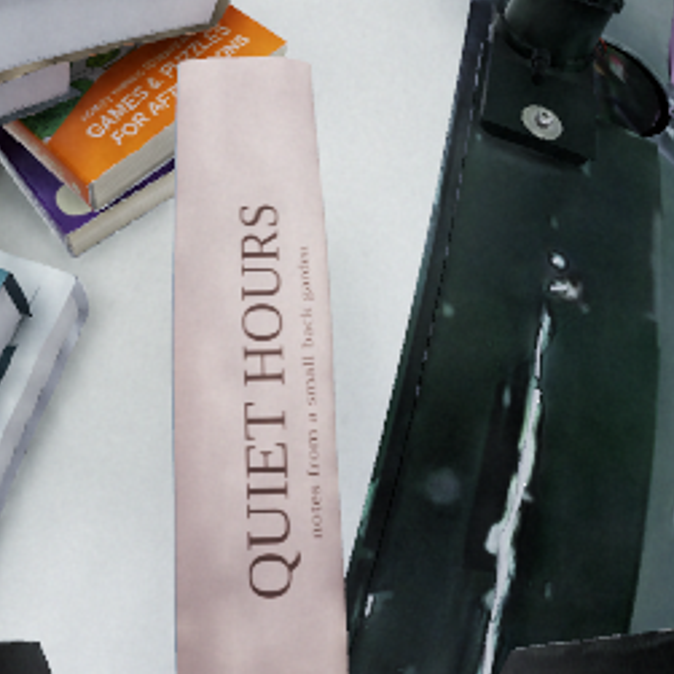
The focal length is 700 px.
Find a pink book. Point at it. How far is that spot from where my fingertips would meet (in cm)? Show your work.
Where the fingertips would meet: at (265, 648), depth ≈ 9.4 cm
Pink book: at (267, 197), depth ≈ 17.9 cm
Ahead = object depth − fingertip depth = 17.9 − 9.4 = 8.5 cm
Right of the fingertips ≈ 0.1 cm
Down from the fingertips ≈ -8.3 cm
Straight-line distance = √(ahead² + right² + down²) = √(8.5² + 0.1² + (-8.3)²) = 11.9 cm
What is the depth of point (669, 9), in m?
0.46
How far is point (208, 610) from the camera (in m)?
0.14
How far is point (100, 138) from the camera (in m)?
0.30
